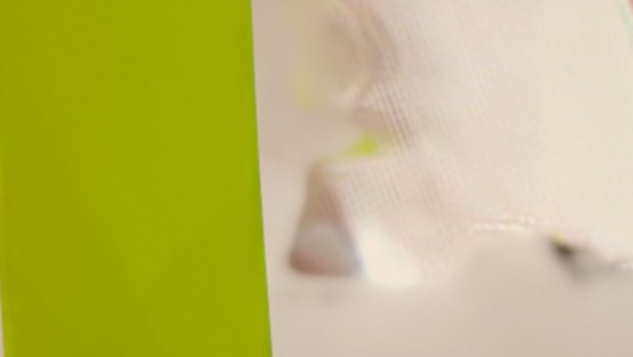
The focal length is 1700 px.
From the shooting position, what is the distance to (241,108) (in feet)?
0.378

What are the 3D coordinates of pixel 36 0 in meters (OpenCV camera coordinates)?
(-0.019, -0.012, 0.116)

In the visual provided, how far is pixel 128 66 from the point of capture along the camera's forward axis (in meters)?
0.115

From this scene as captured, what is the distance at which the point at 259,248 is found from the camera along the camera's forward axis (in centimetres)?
11.4

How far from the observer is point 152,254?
0.368 feet

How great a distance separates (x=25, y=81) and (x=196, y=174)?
13mm

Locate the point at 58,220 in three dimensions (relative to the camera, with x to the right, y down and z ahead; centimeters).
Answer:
(-1.7, 0.3, 11.2)

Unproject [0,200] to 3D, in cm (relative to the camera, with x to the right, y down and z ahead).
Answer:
(-2.1, 0.1, 11.3)

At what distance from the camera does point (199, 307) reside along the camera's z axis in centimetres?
11.2

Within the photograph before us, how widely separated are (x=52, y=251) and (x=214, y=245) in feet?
0.035

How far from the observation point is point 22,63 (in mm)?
115

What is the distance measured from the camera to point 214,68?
116mm

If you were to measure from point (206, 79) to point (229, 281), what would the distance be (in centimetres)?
1.4

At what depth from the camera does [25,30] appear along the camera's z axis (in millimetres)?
115

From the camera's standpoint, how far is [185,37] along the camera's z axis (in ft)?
0.380
